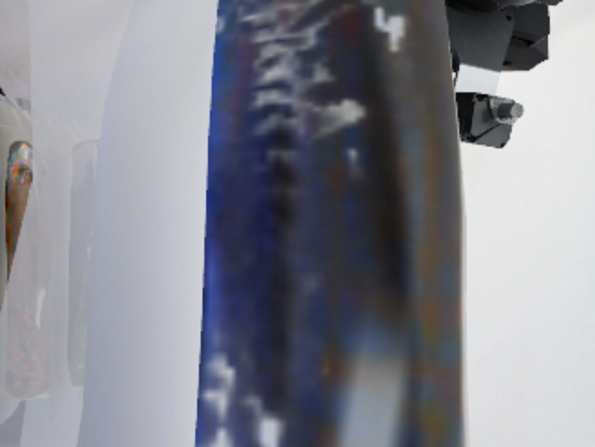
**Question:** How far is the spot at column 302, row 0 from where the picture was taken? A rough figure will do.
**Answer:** approximately 8 centimeters

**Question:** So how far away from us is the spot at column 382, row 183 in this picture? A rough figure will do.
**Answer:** approximately 7 centimeters

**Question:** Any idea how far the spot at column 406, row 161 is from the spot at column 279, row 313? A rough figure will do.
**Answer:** approximately 2 centimeters

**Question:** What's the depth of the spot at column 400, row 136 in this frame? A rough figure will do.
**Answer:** approximately 7 centimeters

